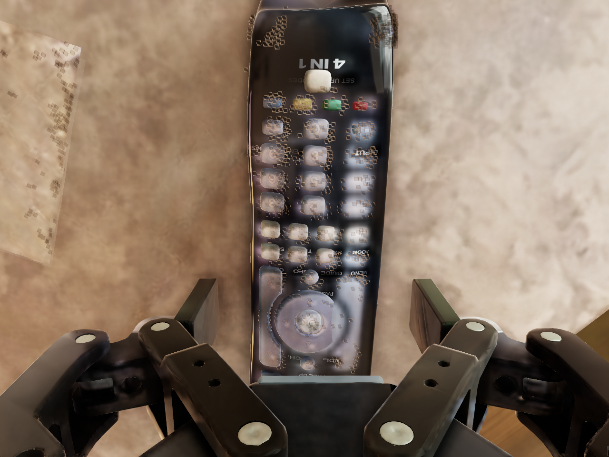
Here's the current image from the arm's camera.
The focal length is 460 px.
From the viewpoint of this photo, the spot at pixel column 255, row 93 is 143mm away.
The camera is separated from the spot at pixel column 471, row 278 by 188mm.
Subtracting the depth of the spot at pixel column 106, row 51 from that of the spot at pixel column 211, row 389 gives -70mm.
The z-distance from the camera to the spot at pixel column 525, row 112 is 171mm.
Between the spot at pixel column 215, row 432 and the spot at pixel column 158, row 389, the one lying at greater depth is the spot at pixel column 158, row 389.
